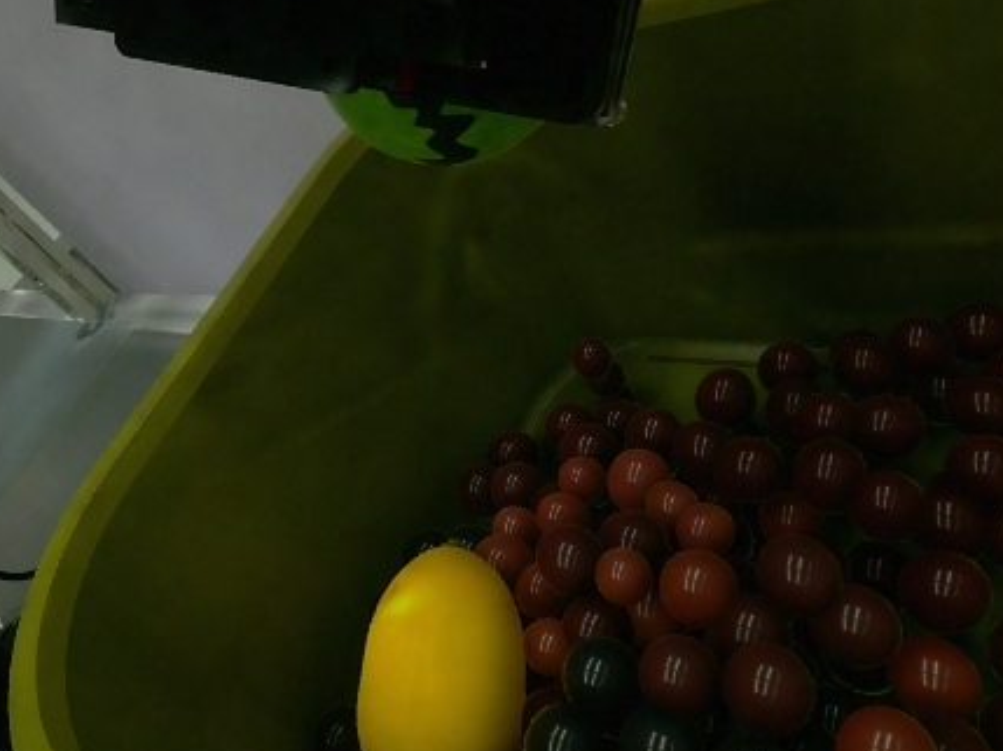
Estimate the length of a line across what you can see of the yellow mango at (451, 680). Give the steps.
Real size ≈ 5.0 cm
Edge pixels: (360, 680), (525, 680)
Size in pixels = 525 - 360 = 165 px
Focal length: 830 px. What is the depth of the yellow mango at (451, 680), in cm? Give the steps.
Distance = focal length · real size / size in pixels = 830 · 5.0 / 165 = 25.2 cm
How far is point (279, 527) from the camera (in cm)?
28.7
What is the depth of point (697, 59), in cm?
27.8
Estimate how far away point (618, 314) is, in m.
0.385
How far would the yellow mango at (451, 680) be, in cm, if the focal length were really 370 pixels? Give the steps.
Distance = focal length · real size / size in pixels = 370 · 5.0 / 165 = 11.2 cm
